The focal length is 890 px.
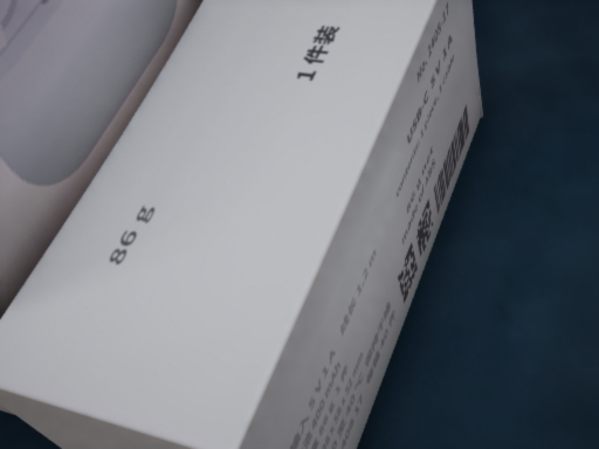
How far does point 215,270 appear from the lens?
16.3 centimetres

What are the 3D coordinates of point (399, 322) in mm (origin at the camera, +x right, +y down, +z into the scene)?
(24, 24, 214)

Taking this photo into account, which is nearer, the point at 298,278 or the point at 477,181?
the point at 298,278

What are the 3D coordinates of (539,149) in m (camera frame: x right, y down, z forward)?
(0.064, -0.020, 0.239)

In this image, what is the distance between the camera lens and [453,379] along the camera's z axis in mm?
208

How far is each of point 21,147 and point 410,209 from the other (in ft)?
0.28

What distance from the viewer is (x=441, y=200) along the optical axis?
228 millimetres

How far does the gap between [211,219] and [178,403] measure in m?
0.04

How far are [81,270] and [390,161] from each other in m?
0.07

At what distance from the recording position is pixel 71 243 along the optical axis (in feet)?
0.58

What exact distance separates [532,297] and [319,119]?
0.07 m

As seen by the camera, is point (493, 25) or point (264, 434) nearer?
point (264, 434)

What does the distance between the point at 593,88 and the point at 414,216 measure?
7.5cm

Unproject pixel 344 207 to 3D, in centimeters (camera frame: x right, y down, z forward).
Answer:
(0.8, -0.3, 16.5)

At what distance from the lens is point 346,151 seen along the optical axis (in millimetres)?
172

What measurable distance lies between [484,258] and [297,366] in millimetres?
82

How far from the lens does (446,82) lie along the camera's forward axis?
210 millimetres

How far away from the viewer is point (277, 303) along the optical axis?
0.16 metres

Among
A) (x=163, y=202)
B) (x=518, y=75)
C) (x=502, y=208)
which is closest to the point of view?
(x=163, y=202)

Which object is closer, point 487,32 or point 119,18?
point 119,18

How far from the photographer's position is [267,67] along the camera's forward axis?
191mm

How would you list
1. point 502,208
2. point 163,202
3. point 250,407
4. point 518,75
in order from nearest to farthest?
1. point 250,407
2. point 163,202
3. point 502,208
4. point 518,75

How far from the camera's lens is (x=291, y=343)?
154 millimetres
